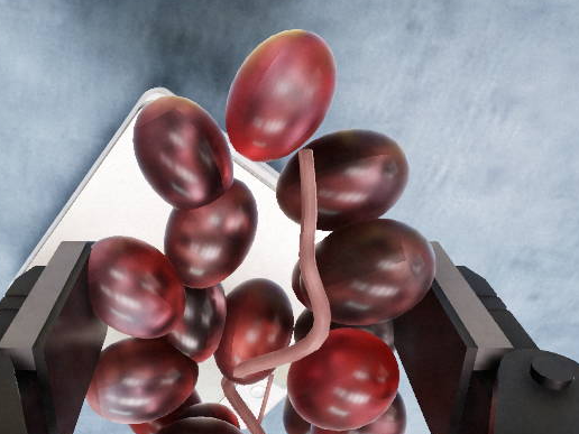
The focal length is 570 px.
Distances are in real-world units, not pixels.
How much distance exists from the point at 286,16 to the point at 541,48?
88 mm

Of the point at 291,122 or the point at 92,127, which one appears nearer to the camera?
the point at 291,122

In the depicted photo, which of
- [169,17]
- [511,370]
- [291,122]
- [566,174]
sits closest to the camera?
[511,370]

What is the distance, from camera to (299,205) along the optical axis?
10.2 centimetres

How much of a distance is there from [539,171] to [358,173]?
0.152 meters

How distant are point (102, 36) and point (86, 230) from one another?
0.219 feet

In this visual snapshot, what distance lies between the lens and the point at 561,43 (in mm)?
206

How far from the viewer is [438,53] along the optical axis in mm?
203

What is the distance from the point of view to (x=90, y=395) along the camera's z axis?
107mm

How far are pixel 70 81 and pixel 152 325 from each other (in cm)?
12.1

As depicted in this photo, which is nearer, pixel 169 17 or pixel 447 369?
pixel 447 369

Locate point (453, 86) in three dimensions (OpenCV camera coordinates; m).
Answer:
(0.057, -0.045, 0.209)

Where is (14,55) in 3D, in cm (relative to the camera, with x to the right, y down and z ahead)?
(-9.3, -5.5, 18.8)

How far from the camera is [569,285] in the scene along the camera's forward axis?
0.821ft

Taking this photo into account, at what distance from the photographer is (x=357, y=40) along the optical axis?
0.198 meters

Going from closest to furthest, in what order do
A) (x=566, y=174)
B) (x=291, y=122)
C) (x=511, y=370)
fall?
1. (x=511, y=370)
2. (x=291, y=122)
3. (x=566, y=174)

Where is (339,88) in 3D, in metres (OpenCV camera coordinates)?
(0.017, -0.045, 0.204)

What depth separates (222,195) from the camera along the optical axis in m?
0.109

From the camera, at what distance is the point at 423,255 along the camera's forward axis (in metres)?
0.093

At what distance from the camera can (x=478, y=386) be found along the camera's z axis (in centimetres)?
8.2

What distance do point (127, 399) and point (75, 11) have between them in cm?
13.5

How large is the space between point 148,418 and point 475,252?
0.167m
